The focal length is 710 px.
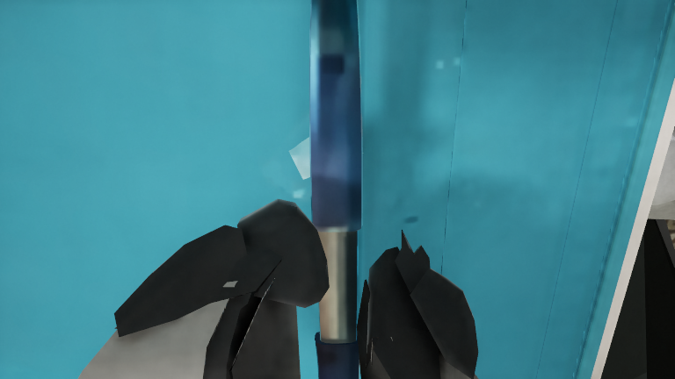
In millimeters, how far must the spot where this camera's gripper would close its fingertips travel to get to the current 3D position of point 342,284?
6

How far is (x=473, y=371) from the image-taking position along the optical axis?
99mm

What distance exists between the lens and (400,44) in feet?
0.447

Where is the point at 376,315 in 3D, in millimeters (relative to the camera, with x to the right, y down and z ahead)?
(6, 20, 112)

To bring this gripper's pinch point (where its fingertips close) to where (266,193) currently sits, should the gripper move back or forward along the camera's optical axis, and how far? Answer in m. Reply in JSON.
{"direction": "forward", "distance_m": 0.027}

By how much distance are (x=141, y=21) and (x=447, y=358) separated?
3.26 inches

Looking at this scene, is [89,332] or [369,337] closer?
[369,337]

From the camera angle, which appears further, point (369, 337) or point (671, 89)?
point (671, 89)

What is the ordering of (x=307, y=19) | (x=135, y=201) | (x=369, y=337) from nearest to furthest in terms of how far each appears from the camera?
(x=369, y=337) → (x=307, y=19) → (x=135, y=201)

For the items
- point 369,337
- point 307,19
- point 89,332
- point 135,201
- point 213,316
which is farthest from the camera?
point 89,332

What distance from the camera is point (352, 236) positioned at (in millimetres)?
118

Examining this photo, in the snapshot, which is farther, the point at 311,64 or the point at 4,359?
the point at 4,359

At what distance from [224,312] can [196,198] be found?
0.073 m

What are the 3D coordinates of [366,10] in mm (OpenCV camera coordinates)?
(5, -33, 132)

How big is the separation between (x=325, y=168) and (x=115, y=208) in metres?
0.067

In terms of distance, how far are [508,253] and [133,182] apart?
8.6cm

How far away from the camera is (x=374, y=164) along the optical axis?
152 millimetres

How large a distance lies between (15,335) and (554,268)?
0.134 metres

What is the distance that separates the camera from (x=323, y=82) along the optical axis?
0.343 ft

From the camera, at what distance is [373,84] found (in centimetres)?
14.1

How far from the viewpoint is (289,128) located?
14.6 centimetres

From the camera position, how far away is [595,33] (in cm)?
13.4

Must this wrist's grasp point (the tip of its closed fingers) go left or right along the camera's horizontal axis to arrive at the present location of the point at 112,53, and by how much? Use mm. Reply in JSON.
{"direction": "left", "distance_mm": 43}

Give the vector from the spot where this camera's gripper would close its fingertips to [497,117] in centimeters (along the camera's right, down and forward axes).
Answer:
(3.2, -3.0, 1.6)

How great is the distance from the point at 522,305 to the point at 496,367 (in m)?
0.022

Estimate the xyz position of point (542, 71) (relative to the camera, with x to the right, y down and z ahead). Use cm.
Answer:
(4.0, -2.3, 13.9)

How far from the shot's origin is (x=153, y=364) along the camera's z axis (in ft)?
0.267
